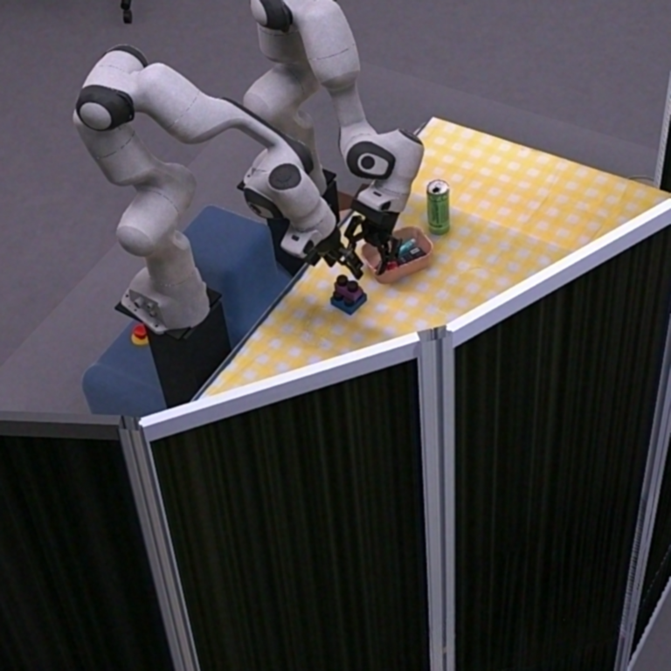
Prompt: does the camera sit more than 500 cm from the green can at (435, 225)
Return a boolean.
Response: False

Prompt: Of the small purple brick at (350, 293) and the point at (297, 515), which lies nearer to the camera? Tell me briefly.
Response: The point at (297, 515) is nearer.

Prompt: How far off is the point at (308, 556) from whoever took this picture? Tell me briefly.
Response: I'd say 219 cm.

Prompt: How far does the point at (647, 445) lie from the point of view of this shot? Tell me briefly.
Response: 249 cm from the camera.

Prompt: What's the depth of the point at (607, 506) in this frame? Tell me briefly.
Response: That's 257 cm.

